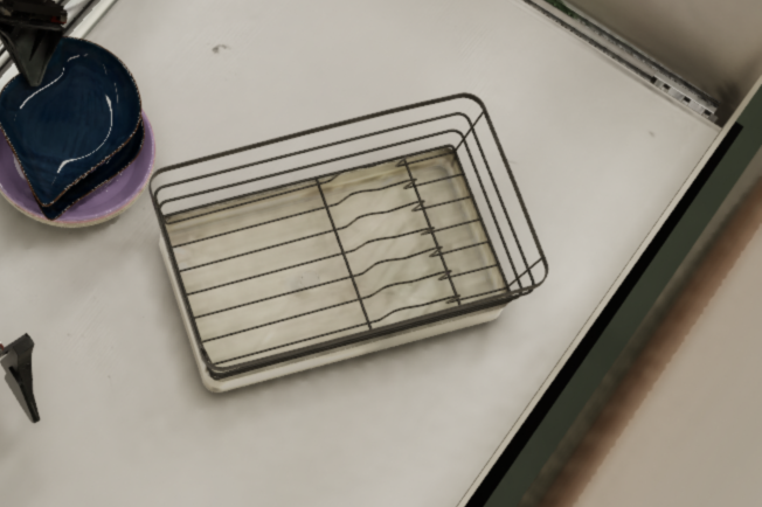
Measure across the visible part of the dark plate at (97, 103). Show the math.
Physical size ≈ 16.9 cm
Opposite edges: (15, 154), (126, 65)
Size in pixels = √((126 − 15)² + (154 − 65)²) = 142 px
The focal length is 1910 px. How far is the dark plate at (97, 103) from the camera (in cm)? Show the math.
Depth = focal length × physical size ÷ size in pixels = 1910 × 16.9 ÷ 142 = 227.3 cm
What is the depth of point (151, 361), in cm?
221.5
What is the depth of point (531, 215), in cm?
231.3
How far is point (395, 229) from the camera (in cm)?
228.9
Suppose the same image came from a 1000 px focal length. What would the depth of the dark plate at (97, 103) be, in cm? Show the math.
Depth = focal length × physical size ÷ size in pixels = 1000 × 16.9 ÷ 142 = 119.0 cm
